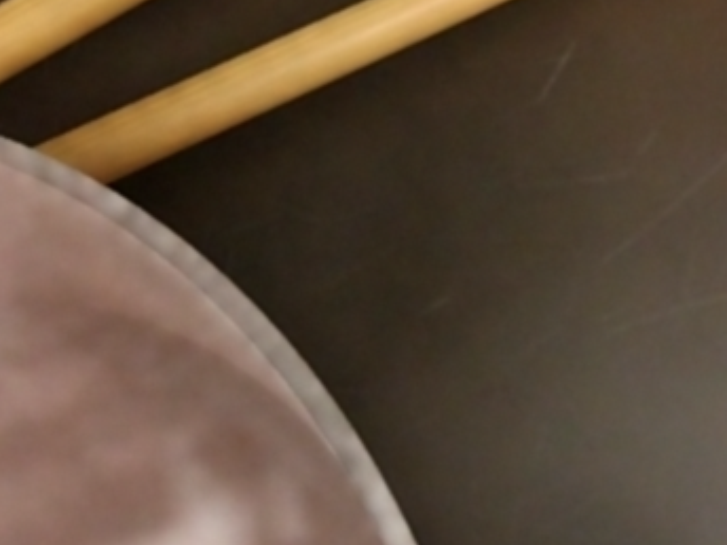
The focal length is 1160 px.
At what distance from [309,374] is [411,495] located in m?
0.050

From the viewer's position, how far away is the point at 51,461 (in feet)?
0.442

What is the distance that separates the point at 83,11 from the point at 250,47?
0.066 feet

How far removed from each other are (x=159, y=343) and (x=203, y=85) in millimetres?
30

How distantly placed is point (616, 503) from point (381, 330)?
0.107 ft

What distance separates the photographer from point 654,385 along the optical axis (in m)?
0.122

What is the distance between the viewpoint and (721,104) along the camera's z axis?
125 mm

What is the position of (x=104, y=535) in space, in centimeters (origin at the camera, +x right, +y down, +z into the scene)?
(-2.9, 3.0, 13.2)

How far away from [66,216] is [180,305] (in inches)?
0.61

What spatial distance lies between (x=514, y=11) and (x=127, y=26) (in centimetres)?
4.8

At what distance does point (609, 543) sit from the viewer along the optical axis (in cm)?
12.0

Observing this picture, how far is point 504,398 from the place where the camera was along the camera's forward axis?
0.414ft

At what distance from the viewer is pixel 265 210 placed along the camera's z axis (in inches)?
5.43

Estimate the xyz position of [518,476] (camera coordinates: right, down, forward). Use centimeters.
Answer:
(1.7, 2.2, 12.4)

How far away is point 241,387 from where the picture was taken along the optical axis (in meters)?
0.127

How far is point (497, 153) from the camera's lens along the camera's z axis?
13.1 cm

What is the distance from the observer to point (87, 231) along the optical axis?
9.9 centimetres

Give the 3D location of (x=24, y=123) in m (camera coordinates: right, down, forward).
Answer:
(-0.042, -0.018, 0.149)
